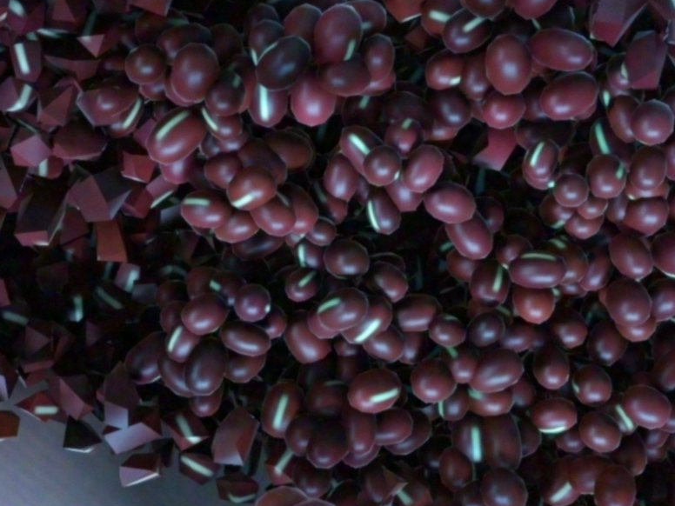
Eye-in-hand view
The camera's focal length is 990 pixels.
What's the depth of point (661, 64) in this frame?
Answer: 137 mm
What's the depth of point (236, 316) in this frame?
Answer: 151 mm
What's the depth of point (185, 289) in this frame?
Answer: 152 mm
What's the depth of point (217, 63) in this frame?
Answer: 131 mm
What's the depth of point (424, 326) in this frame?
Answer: 147 mm
